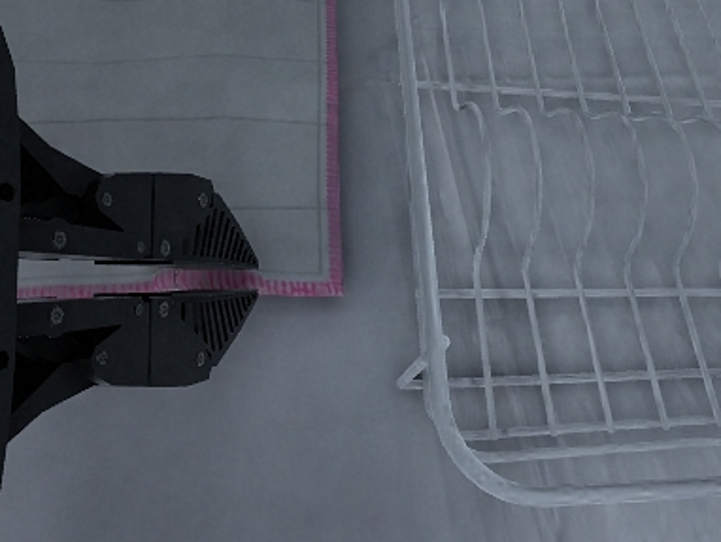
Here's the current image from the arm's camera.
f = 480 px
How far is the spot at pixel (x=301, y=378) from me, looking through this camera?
around 227 mm
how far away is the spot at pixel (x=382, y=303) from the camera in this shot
around 244 mm
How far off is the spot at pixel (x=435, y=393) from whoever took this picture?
around 134 mm
